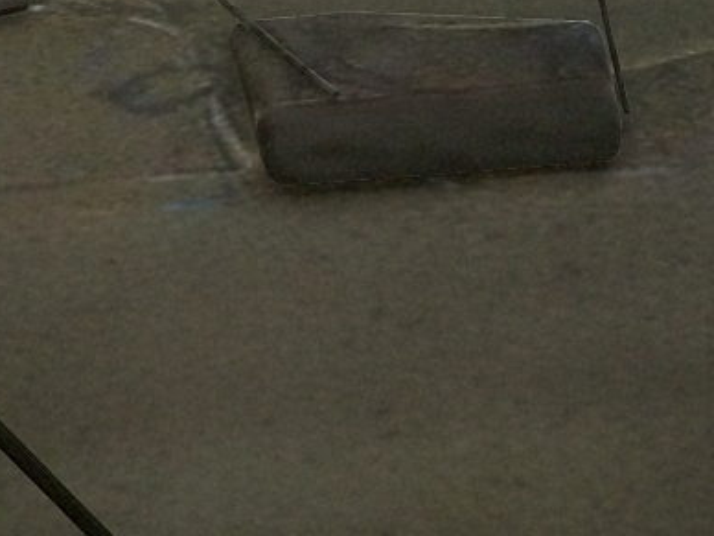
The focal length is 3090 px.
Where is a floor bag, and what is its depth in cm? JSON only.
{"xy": [569, 105], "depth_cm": 272.5}
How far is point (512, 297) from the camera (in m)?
2.585
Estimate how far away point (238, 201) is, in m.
2.739
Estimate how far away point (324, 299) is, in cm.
260.7
